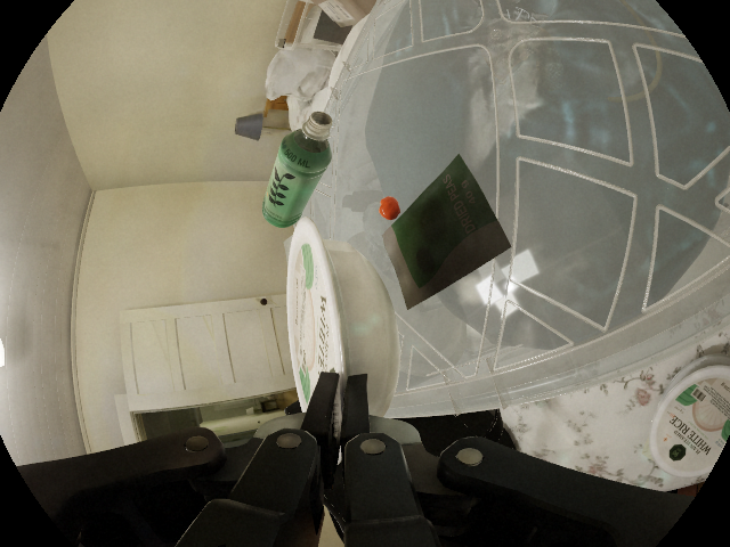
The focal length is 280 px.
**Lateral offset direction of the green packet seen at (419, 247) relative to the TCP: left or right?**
right

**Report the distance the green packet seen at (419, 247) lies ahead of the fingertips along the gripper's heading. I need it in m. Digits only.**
0.094

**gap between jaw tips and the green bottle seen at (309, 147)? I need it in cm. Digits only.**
26.7

